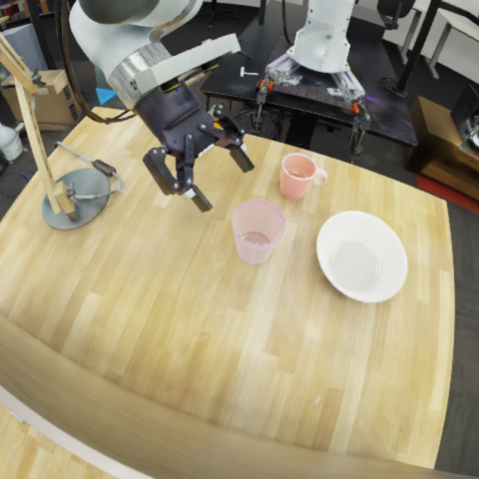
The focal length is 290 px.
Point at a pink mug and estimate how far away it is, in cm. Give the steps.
Location: (290, 188)
Edge pixels: (280, 184), (316, 163)
Span in pixels = sqrt((316 - 280)^2 + (184 - 163)^2) = 42 px
Real span: about 7.3 cm
Distance = focal length * real span / span in pixels = 290 * 7.3 / 42 = 50.4 cm
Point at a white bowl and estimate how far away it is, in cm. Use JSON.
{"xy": [342, 256], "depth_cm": 46.2}
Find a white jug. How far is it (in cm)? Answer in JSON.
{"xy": [13, 149], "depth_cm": 148.1}
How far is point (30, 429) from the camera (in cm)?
30.0
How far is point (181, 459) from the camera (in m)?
0.128
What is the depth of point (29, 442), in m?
0.289
